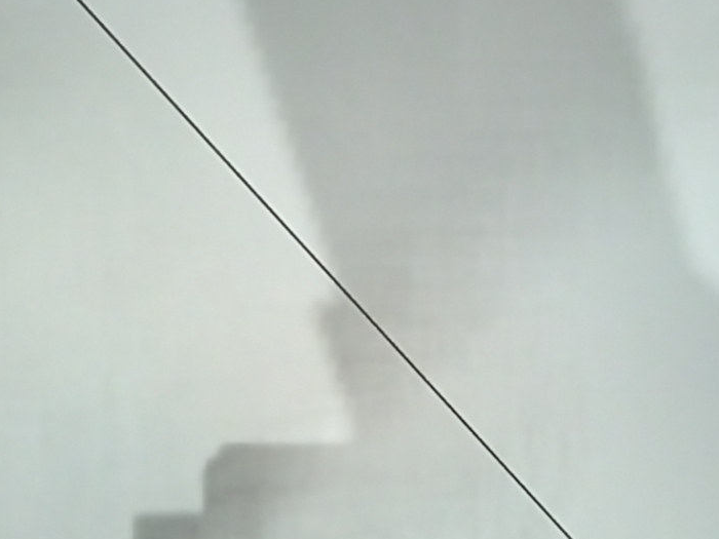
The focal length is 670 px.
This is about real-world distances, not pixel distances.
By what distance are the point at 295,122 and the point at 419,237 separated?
0.032 meters

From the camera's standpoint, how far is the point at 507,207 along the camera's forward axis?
13.7 centimetres

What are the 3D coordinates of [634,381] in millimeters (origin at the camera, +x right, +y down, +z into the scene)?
(56, 23, 140)

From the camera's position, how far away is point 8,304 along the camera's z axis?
123mm

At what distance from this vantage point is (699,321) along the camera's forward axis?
14.2cm

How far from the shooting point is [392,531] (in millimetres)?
131

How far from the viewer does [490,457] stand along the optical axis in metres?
0.135

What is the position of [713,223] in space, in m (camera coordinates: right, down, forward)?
(0.071, -0.009, 0.143)

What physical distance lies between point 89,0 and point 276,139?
0.042 metres

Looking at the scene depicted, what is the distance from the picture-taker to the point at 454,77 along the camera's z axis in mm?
137

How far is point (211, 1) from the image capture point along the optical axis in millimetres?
131

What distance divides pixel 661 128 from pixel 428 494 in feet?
0.284

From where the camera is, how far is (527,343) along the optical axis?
0.137 metres

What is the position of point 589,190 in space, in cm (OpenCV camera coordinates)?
(4.5, -1.5, 14.0)

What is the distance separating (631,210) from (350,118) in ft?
0.194

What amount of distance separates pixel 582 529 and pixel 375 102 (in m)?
0.096

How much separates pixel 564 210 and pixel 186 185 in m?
0.074

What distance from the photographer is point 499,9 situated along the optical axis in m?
0.139
